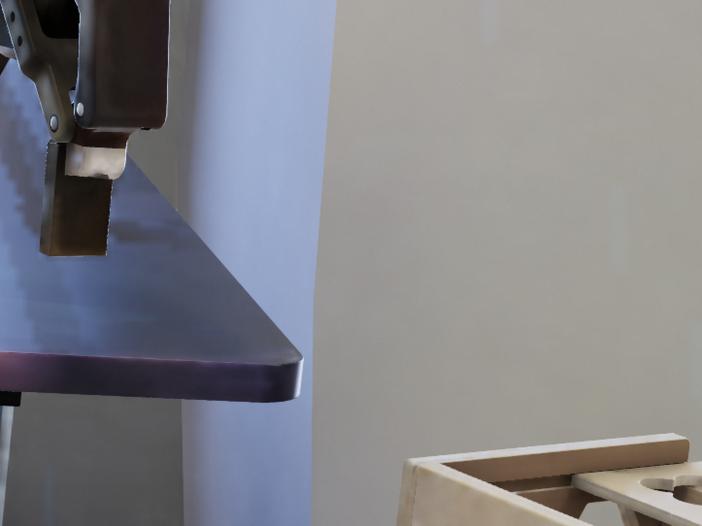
The picture puts point <56, 293> at a depth of 1.49 meters.
The picture puts point <374, 471> at a depth of 2.51 meters.
The picture puts point <565, 217> at a depth of 2.49 meters.
